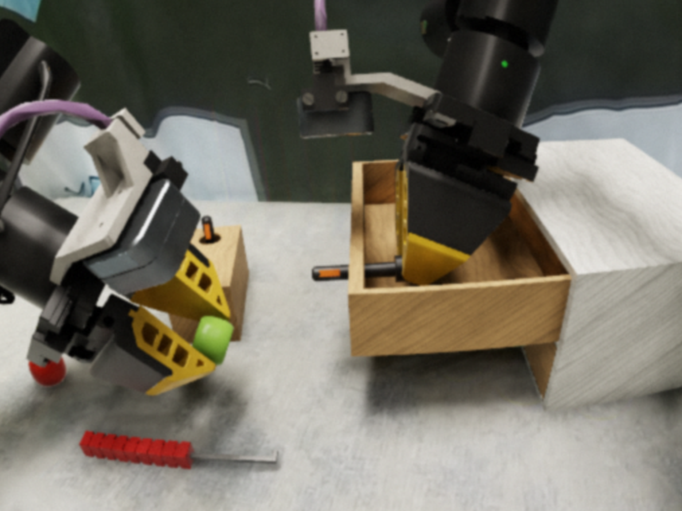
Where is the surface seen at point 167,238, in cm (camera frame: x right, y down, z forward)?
(-6.9, -0.6, 19.2)

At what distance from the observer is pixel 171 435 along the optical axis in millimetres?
289

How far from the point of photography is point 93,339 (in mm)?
232

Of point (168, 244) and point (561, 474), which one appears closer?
point (168, 244)

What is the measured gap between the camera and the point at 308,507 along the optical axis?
9.59 inches

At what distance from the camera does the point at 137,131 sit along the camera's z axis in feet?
0.668

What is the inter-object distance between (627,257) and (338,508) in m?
0.200

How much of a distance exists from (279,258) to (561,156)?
27.2 cm

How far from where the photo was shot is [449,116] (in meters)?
0.228

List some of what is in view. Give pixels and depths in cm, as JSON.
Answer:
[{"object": "hook", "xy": [136, 447], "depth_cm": 26.4}]

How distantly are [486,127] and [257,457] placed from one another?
8.34 inches

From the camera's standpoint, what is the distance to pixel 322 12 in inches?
9.85

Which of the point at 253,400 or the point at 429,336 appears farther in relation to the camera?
the point at 253,400

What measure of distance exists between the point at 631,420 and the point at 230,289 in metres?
0.282

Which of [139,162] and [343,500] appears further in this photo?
[343,500]

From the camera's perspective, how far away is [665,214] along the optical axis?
27.8 cm

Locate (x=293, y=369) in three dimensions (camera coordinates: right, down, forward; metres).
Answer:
(-0.031, 0.079, 0.342)

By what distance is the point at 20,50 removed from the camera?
216mm
